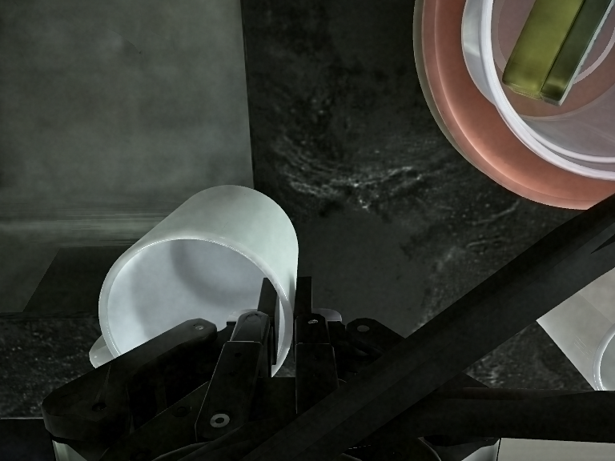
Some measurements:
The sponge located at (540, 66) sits 6.1in from the camera.
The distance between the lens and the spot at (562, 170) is 8.7in.
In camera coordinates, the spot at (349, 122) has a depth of 10.9in.
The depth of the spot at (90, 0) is 15.5in.
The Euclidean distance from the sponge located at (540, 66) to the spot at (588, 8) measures 0.8in.
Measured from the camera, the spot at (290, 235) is 9.8in away.
